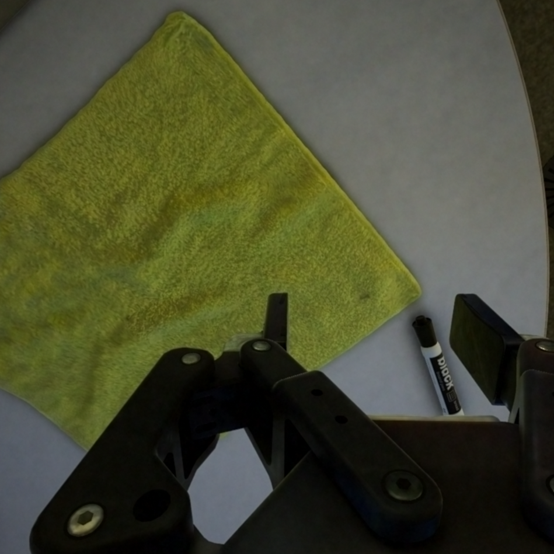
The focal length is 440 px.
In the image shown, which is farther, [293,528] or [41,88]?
[41,88]

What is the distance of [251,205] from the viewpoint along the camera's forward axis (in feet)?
1.23

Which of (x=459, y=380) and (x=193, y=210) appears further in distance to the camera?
(x=459, y=380)

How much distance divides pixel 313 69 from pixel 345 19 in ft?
0.14

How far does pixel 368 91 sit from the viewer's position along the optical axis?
359mm

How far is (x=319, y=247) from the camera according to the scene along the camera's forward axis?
0.39m

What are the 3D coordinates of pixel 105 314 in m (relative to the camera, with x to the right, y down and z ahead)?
(-0.157, 0.035, 0.401)

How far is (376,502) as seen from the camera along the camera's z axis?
0.211 ft

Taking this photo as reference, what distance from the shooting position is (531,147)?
371mm

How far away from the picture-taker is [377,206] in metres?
0.38

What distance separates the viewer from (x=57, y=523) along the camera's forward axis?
6.6 cm

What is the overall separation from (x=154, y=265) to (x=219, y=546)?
335 millimetres

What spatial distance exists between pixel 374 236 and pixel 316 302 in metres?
0.08

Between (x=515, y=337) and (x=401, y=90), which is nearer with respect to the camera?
(x=515, y=337)

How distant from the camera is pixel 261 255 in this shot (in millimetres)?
387

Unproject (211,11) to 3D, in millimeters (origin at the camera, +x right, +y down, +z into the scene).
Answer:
(-52, -208, 343)

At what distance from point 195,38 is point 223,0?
3.7 cm
